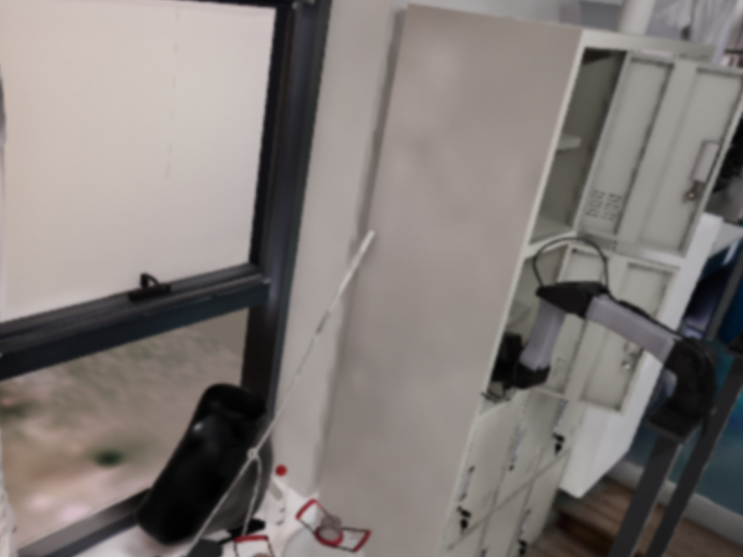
The grey locker door at (680, 116) appears at a camera distance of 1.60 meters.
The range from the camera to the locker at (487, 456) is 1.97 meters.
